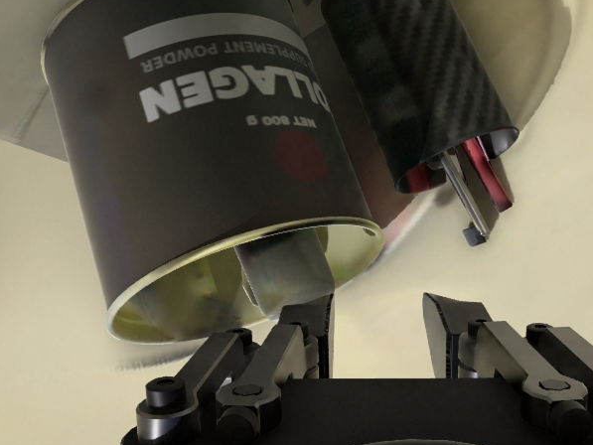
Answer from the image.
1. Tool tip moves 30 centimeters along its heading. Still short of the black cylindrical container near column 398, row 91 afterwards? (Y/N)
N
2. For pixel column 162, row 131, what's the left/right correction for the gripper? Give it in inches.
left 3.4 inches
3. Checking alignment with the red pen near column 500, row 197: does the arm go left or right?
right
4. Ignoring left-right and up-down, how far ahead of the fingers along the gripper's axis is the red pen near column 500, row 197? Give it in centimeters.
approximately 15.8 centimeters
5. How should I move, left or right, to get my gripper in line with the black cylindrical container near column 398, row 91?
right
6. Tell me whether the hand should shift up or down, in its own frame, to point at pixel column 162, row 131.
up
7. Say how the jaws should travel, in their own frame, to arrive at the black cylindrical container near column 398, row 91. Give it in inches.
right 0.6 inches, up 2.5 inches and forward 5.3 inches
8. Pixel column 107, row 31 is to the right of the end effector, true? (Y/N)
N
